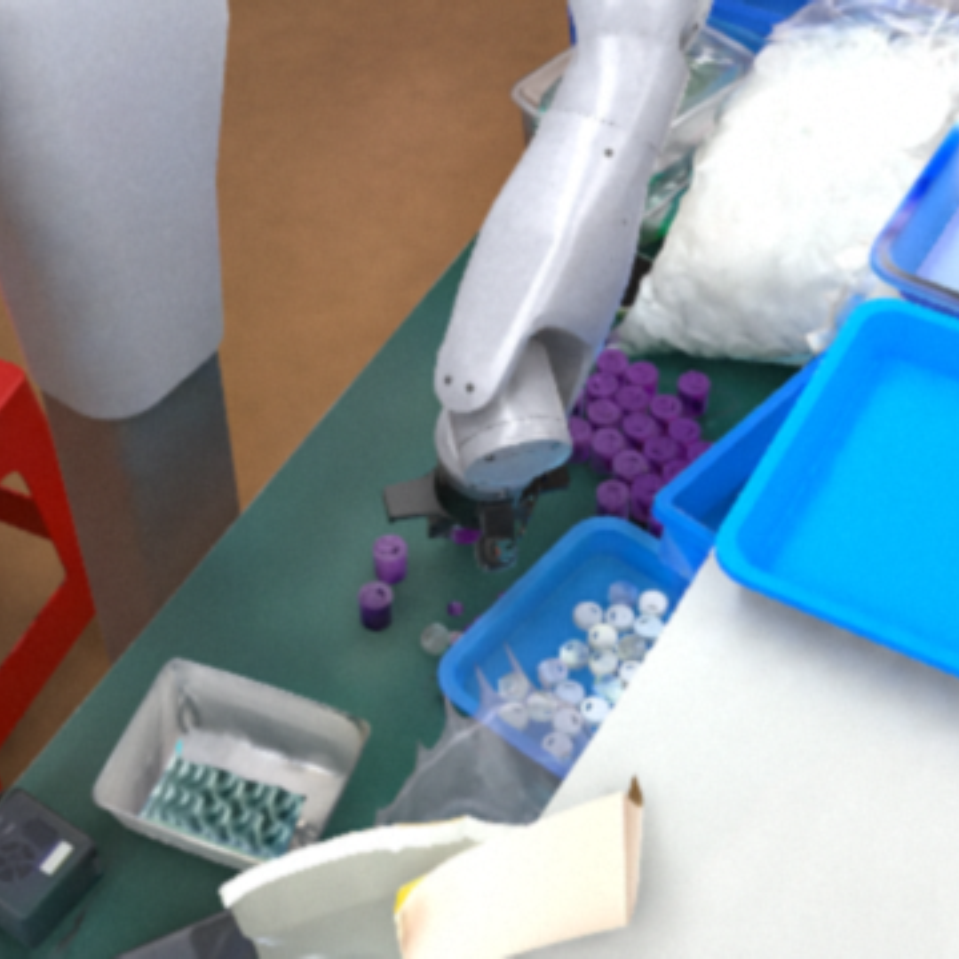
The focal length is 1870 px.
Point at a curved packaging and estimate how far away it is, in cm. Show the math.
Position in the image: (486, 893)
Endpoints: (402, 950), (638, 847)
Span in the image = √((638 - 402)² + (950 - 847)²) = 257 px
True span ≈ 11.7 cm
Depth = focal length · true span / span in the image = 1870 · 11.7 / 257 = 85.1 cm
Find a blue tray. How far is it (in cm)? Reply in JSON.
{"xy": [955, 472], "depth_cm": 100.4}
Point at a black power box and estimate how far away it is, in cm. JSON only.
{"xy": [19, 856], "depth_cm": 131.5}
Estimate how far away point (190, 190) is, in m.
1.35
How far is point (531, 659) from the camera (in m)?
1.47
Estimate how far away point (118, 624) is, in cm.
171.7
